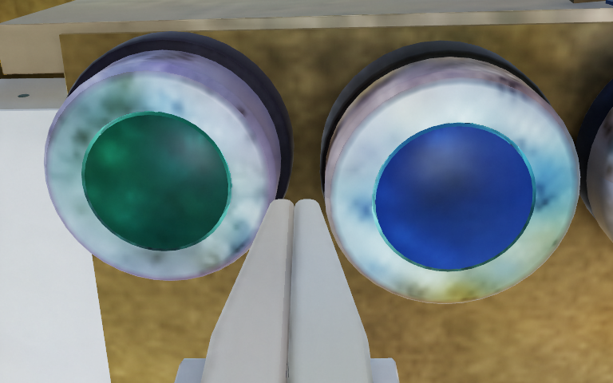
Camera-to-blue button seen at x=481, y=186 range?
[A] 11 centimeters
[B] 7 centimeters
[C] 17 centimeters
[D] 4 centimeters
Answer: [C]
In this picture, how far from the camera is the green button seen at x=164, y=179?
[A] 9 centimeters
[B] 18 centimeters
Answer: [B]
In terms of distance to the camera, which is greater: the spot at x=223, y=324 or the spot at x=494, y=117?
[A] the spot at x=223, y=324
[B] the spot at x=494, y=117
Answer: [B]
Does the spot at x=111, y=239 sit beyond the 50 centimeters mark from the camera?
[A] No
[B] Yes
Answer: [A]
